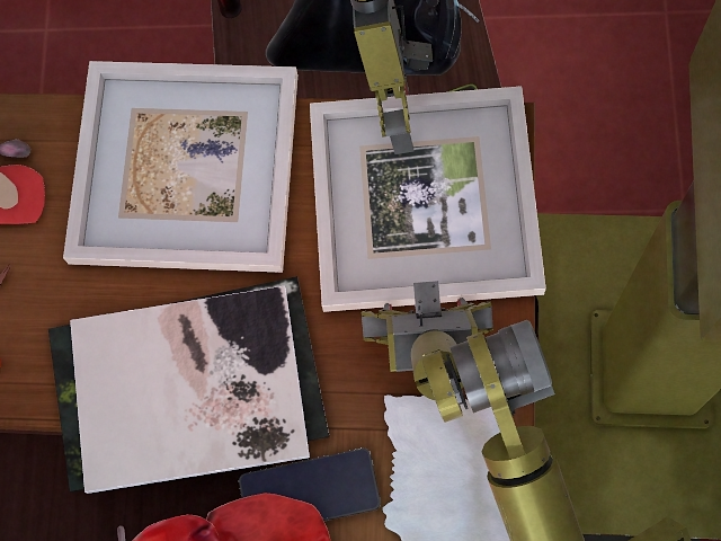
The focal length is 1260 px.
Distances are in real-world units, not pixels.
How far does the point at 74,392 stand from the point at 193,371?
142mm

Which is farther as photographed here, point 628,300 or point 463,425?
point 628,300

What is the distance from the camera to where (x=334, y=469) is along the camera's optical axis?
1.430 m

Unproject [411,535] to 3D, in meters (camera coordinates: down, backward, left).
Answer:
(0.296, -1.400, -0.057)

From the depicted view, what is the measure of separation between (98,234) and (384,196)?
0.350m

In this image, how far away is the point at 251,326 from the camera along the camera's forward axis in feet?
4.836

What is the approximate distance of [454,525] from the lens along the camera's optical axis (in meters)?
1.392

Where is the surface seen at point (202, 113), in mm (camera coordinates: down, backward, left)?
(-196, -1566, 197)

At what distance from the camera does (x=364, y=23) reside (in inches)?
53.14

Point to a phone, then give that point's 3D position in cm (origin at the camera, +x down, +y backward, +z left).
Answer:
(328,487), at (24.6, -142.4, 3.6)

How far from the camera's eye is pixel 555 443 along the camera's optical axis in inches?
74.37

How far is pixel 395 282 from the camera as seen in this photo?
1.487m

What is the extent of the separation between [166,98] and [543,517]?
0.742 metres

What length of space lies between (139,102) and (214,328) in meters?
0.315

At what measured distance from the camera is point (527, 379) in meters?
1.100

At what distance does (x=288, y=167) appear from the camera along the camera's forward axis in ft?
5.023

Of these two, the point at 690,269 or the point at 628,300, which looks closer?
the point at 690,269

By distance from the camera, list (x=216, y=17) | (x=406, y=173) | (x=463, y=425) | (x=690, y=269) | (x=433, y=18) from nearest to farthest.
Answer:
1. (x=690, y=269)
2. (x=463, y=425)
3. (x=406, y=173)
4. (x=433, y=18)
5. (x=216, y=17)
